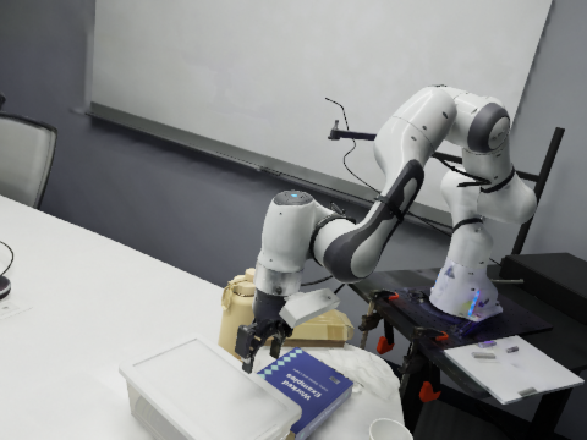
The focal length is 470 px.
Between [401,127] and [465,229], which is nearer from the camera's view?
[401,127]

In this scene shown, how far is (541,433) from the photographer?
6.325ft

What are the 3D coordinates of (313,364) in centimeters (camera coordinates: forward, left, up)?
(116.9, -5.2, -36.3)

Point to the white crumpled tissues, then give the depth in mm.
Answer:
[369, 375], 1230 mm

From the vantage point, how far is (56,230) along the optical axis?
1750 millimetres

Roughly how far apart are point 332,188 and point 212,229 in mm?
819

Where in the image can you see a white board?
(516,361)

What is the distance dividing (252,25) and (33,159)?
118.1cm

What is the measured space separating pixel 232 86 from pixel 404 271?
1.43 metres

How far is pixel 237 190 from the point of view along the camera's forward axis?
8.663 feet

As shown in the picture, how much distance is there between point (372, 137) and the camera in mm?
1707

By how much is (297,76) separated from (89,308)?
1.47 meters

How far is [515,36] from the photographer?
1809 mm

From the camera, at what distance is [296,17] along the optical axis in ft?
7.34

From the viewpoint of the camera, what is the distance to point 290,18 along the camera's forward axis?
225.4 centimetres

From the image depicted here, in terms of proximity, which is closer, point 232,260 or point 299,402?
point 299,402

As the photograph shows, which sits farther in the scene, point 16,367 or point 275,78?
point 275,78

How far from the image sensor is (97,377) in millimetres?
1079

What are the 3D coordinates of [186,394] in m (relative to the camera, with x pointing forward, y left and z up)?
(0.910, 0.202, -0.332)
